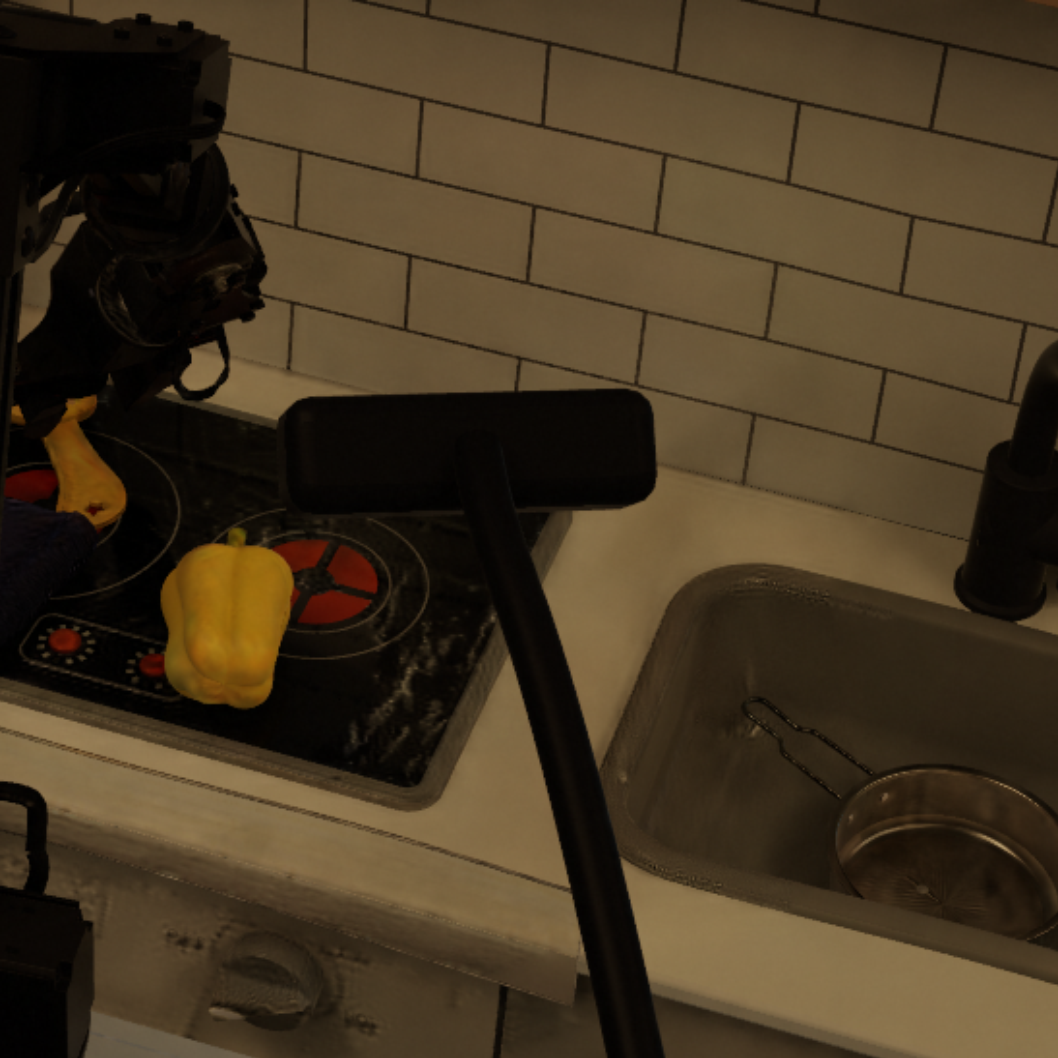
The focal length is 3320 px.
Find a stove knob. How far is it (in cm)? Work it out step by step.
Pixel: (269, 989)
Edges: (216, 971), (320, 989)
Span in pixels = √((320 - 216)² + (989 - 971)²) = 106 px
True span ≈ 3.9 cm
Distance = focal length · true span / span in pixels = 3320 · 3.9 / 106 = 122.2 cm
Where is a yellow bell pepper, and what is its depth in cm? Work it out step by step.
Pixel: (236, 645)
Edges: (162, 608), (287, 624)
Span in pixels = √((287 - 162)² + (624 - 608)²) = 126 px
True span ≈ 4.7 cm
Distance = focal length · true span / span in pixels = 3320 · 4.7 / 126 = 123.8 cm
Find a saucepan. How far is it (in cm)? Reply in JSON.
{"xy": [1016, 886], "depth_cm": 129.3}
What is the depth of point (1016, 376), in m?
1.29
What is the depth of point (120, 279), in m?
1.22
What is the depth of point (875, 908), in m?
1.18
